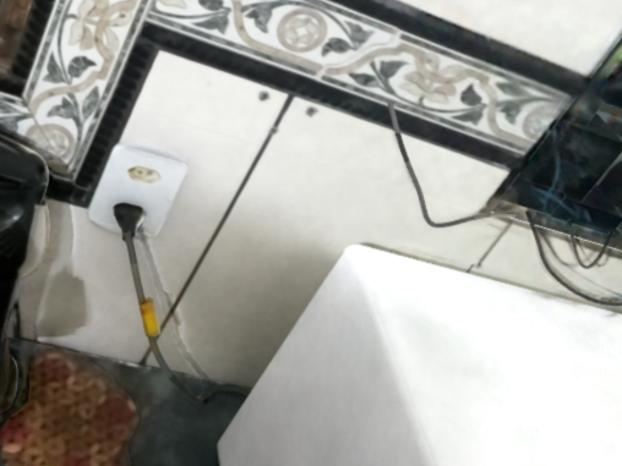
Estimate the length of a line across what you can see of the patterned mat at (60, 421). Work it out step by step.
Actual size ≈ 16.4 cm
Edge pixels: (6, 421), (138, 421)
Apparent size = 138 − 6 = 132 px
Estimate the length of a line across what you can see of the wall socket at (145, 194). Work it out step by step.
Actual size ≈ 8.7 cm
Edge pixels: (101, 176), (170, 205)
Apparent size = √((170 − 101)² + (205 − 176)²) = 75 px
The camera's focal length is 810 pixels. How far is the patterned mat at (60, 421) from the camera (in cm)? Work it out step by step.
Distance from the camera = focal length × actual size / apparent size = 810 × 16.4 / 132 = 100.6 cm
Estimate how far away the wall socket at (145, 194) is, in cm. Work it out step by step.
Distance from the camera = focal length × actual size / apparent size = 810 × 8.7 / 75 = 94.0 cm
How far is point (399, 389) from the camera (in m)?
0.688
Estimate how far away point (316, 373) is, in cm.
82.1
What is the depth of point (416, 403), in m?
0.673
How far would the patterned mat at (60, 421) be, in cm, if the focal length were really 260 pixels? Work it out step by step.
Distance from the camera = focal length × actual size / apparent size = 260 × 16.4 / 132 = 32.3 cm
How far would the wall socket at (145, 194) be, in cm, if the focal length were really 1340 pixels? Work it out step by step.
Distance from the camera = focal length × actual size / apparent size = 1340 × 8.7 / 75 = 155.4 cm
